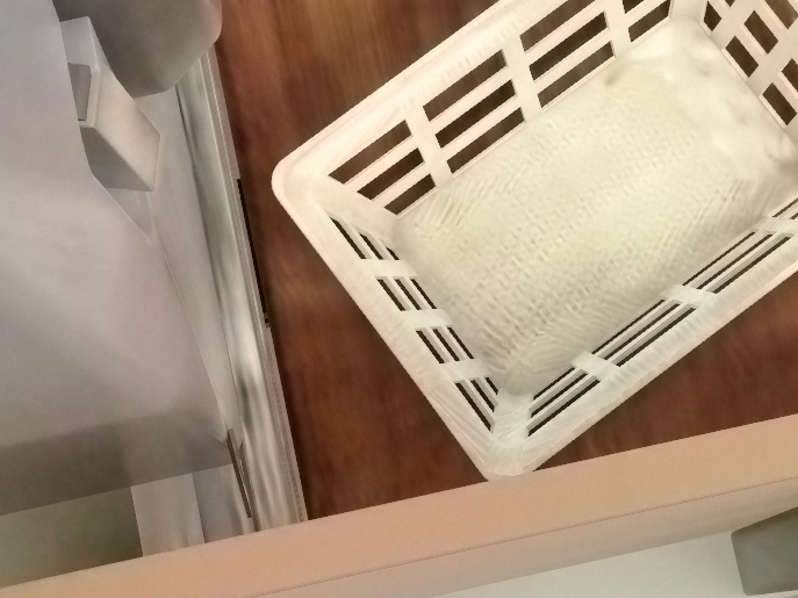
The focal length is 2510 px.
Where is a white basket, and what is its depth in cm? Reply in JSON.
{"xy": [555, 253], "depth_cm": 68.8}
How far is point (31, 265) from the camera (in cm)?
34.0
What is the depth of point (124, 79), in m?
0.476
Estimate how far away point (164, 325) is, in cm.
49.9
